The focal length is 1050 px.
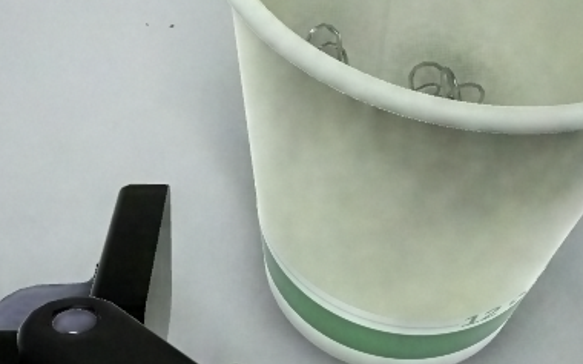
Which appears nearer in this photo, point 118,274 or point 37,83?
point 118,274

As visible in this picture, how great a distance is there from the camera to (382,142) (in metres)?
0.15

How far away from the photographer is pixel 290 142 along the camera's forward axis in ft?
0.56

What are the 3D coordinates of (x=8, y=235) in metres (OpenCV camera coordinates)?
(-0.067, 0.013, 0.249)

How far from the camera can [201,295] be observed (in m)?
0.24

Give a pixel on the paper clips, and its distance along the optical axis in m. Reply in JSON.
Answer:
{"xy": [456, 95], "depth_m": 0.233}

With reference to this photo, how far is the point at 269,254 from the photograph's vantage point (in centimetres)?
22.5

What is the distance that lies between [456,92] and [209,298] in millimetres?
73

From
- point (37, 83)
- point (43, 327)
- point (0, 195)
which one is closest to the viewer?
point (43, 327)

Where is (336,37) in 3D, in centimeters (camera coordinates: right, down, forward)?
(1.0, -3.1, 22.5)

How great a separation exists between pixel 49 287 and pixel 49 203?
12.9cm

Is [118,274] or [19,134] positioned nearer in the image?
[118,274]

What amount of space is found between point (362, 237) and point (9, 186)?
111 mm

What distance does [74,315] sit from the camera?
11.1 centimetres

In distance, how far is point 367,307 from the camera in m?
0.20

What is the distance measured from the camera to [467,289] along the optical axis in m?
0.19

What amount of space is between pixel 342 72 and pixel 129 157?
5.22 inches

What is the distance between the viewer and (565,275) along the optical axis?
25.0 cm
